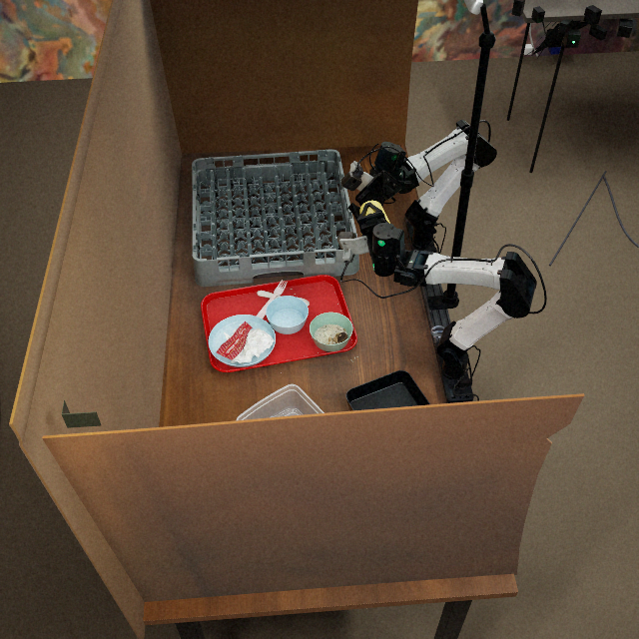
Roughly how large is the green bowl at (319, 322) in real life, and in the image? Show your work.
Actual span ≈ 11.9 cm
Edges: (309, 331), (352, 331)
Span in pixels = 352 - 309 = 43 px
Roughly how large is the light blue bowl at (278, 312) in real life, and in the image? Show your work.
Actual span ≈ 11.5 cm
Edges: (266, 315), (307, 315)
Span in pixels = 307 - 266 = 41 px
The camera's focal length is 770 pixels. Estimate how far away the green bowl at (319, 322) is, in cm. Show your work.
Depth = focal length * actual span / span in pixels = 770 * 11.9 / 43 = 213.1 cm
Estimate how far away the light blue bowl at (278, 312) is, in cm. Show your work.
Depth = focal length * actual span / span in pixels = 770 * 11.5 / 41 = 216.0 cm
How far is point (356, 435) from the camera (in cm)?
117.9
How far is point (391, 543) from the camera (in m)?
1.52
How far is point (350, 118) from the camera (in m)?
2.66
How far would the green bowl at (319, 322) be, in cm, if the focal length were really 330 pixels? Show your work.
Depth = focal length * actual span / span in pixels = 330 * 11.9 / 43 = 91.3 cm
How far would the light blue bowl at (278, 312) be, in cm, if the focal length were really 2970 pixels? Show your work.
Depth = focal length * actual span / span in pixels = 2970 * 11.5 / 41 = 833.0 cm
